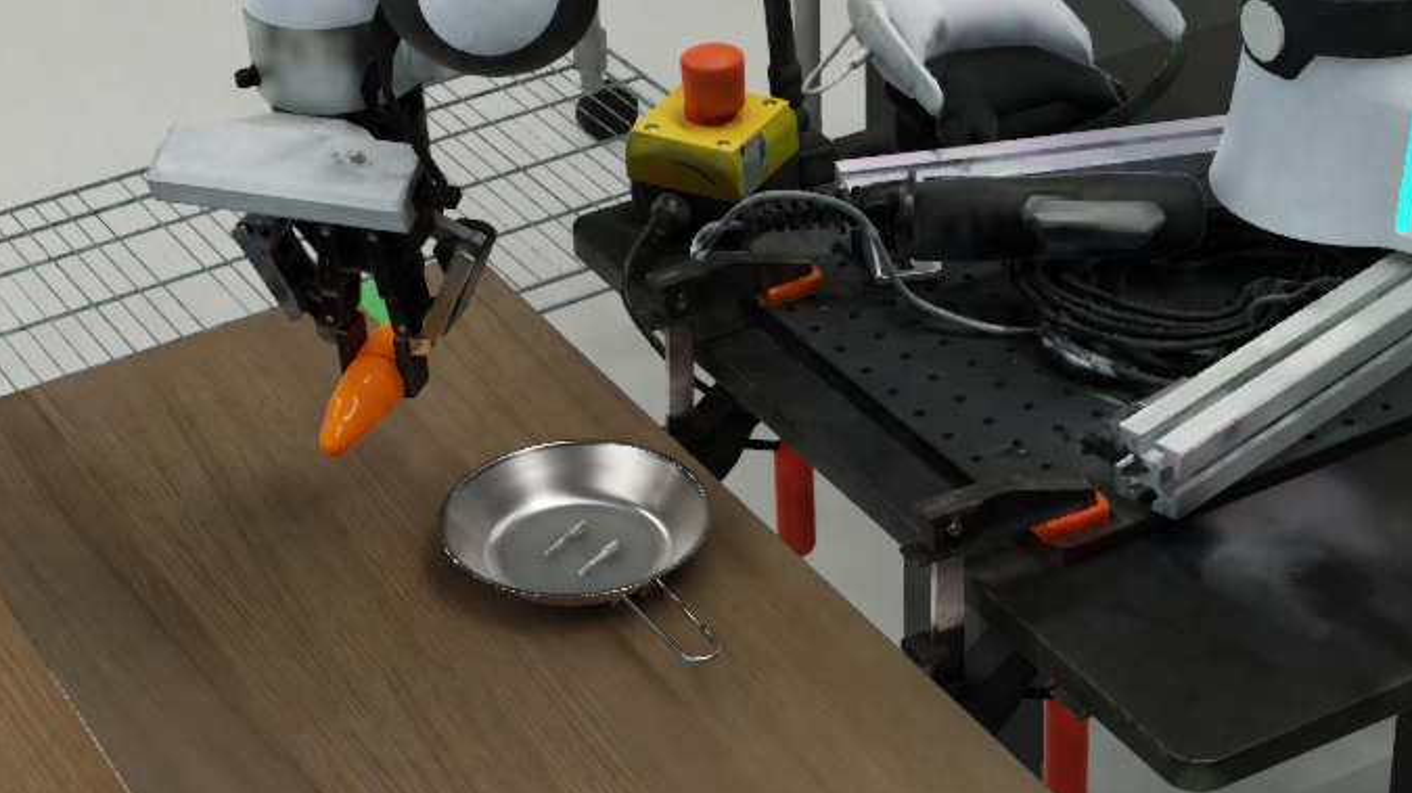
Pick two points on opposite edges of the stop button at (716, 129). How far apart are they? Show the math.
True size ≈ 10.4 cm
Endpoints: (625, 169), (785, 100)
Apparent size = √((785 - 625)² + (169 - 100)²) = 174 px
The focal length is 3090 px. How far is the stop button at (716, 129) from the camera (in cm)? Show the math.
Distance = focal length × true size / apparent size = 3090 × 10.4 / 174 = 184.7 cm
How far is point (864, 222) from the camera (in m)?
1.655
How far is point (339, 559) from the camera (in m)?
1.563
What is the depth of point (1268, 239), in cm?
172.2
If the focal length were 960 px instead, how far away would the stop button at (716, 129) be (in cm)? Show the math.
Distance = focal length × true size / apparent size = 960 × 10.4 / 174 = 57.4 cm
